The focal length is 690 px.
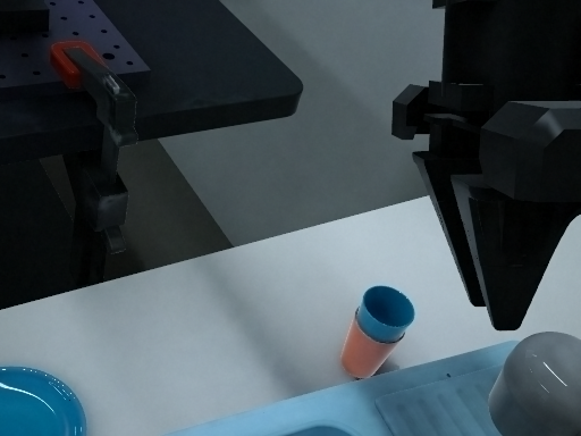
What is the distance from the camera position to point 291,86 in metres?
0.630

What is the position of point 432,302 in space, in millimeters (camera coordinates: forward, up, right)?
(637, -78, 131)

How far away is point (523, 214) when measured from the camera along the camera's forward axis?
27.8 centimetres

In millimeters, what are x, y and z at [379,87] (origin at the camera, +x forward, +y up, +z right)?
(1069, 201, 138)

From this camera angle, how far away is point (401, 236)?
0.695m

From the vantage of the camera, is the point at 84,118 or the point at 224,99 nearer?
the point at 84,118

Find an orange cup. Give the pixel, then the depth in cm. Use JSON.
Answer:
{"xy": [364, 349], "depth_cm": 52.2}

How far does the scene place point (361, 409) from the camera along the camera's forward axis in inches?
16.11

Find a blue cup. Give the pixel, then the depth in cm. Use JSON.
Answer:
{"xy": [376, 312], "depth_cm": 54.5}

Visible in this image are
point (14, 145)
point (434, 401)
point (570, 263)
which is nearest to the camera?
point (434, 401)

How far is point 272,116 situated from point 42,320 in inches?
10.32

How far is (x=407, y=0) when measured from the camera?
985mm

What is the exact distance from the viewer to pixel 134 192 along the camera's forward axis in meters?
1.613

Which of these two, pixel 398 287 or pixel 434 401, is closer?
pixel 434 401

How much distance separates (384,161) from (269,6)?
15.25 inches

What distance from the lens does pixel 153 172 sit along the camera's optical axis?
5.523 ft

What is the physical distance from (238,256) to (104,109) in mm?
183

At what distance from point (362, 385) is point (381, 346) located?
0.096 meters

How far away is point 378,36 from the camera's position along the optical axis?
1.048 m
